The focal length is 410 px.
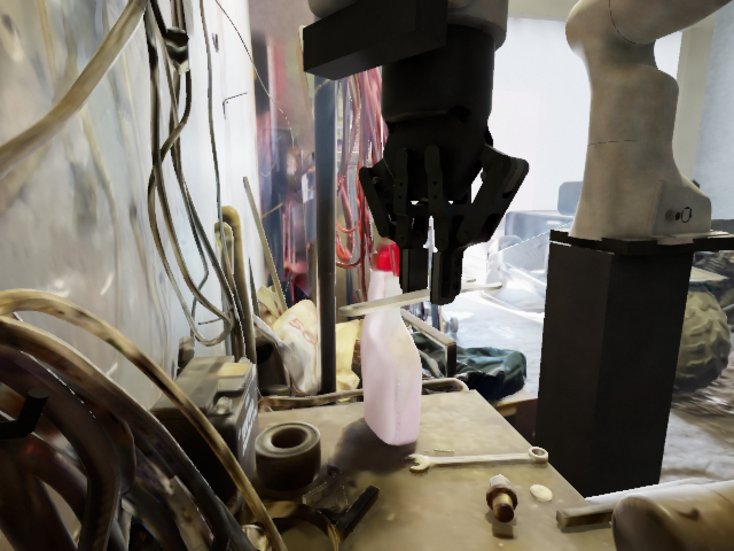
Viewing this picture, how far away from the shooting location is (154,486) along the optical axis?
220mm

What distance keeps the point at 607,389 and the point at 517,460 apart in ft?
0.906

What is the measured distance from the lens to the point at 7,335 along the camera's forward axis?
0.132m

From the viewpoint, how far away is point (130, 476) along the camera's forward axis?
207mm

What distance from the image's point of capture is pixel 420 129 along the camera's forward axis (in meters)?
0.280

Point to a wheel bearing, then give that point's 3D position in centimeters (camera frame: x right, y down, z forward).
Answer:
[289, 467], at (-7.1, 17.8, 38.4)

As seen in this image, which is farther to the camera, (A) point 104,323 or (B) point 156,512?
(B) point 156,512

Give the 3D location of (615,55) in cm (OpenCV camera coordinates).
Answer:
(36.1, -31.9, 59.1)

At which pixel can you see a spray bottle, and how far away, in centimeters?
[387, 339], 45.5 centimeters

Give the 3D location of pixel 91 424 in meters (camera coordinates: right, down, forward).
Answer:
(-0.109, 0.059, 0.167)

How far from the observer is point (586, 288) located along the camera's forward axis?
2.025 ft

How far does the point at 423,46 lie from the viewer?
214 mm

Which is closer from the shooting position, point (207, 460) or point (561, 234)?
point (207, 460)

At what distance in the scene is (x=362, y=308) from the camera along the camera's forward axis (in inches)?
9.88

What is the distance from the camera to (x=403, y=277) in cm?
30.5

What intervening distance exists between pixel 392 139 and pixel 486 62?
7.9 centimetres

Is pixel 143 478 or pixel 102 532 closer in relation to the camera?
pixel 102 532

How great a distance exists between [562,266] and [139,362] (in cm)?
63.7

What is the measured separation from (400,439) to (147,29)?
49.7 cm
